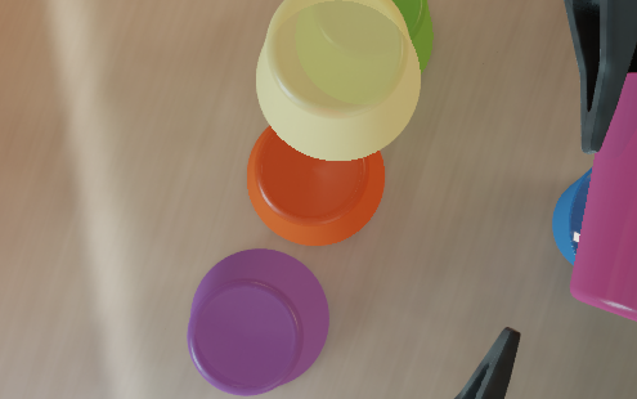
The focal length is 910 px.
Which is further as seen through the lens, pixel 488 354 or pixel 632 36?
pixel 488 354

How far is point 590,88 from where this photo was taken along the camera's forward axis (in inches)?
13.72

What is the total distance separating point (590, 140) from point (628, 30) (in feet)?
0.14

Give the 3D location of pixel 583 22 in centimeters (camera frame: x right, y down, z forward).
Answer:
(10.5, -7.0, 36.0)

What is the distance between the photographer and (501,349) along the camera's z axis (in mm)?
331

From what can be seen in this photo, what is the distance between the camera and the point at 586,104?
347mm

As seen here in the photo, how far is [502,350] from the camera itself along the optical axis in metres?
0.33

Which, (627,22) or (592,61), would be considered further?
(592,61)

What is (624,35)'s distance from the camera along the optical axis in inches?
12.62

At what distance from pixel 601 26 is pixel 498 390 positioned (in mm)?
135

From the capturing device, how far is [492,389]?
1.057ft

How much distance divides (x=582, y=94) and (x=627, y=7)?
4.5 cm

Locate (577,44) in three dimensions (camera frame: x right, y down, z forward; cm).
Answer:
(10.2, -6.1, 36.0)

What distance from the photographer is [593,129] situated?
33.4cm

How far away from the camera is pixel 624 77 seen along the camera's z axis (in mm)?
325

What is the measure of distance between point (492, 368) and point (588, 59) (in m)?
0.12
